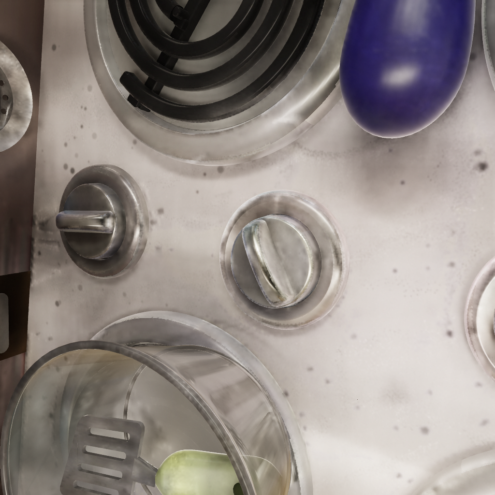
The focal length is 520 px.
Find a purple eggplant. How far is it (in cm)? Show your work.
Position in the image: (429, 53)
Opposite edges: (339, 69), (466, 69)
Size in pixels = 466 - 339 = 127 px
True size: about 3.5 cm
Distance from the camera = focal length * true size / size in pixels = 520 * 3.5 / 127 = 14.3 cm
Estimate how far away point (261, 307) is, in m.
0.201
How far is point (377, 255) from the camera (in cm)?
18.3
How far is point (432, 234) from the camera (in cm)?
17.3
